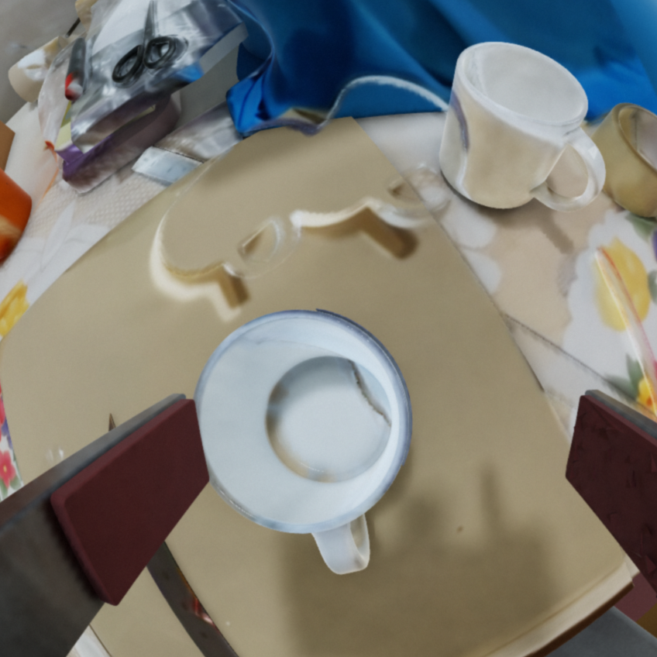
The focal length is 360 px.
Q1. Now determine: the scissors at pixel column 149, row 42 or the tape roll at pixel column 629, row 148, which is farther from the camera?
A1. The scissors, it's more distant.

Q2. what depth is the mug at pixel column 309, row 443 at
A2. Estimated at 20.6 cm.

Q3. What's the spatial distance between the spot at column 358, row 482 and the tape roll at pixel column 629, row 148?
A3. About 29.6 cm, straight-line.

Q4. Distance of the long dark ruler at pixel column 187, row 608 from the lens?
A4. The depth is 19.3 cm.

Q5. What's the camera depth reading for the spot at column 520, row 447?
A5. 19.1 cm.

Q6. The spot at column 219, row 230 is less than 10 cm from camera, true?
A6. no

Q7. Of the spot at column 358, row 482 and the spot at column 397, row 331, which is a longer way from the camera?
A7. The spot at column 397, row 331, it's more distant.

